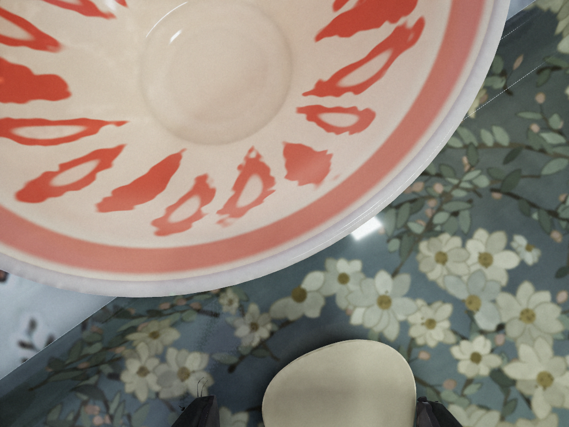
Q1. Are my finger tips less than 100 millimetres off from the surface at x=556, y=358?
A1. Yes

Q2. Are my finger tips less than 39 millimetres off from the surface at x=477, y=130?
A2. No

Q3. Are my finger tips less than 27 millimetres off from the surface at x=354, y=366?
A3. Yes

